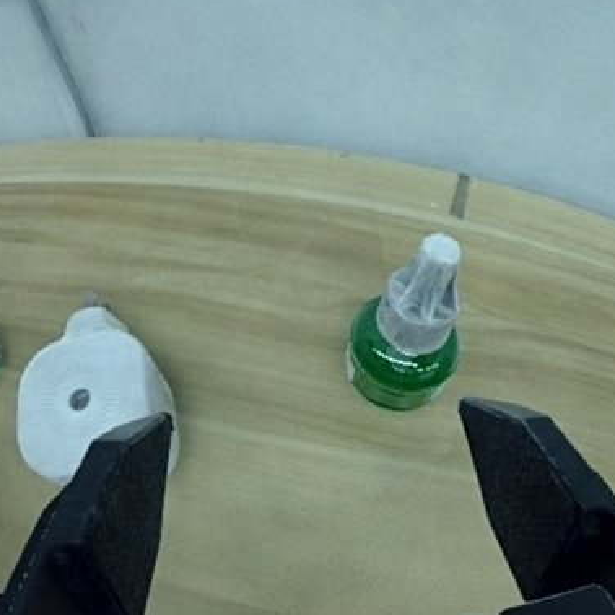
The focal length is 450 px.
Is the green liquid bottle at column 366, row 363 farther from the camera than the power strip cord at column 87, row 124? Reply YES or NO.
NO
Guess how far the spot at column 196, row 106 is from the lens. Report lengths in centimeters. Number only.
28.7
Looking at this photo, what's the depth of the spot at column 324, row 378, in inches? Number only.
7.5
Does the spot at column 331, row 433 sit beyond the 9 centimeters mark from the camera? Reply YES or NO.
YES
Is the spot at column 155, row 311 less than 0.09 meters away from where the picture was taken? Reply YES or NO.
NO
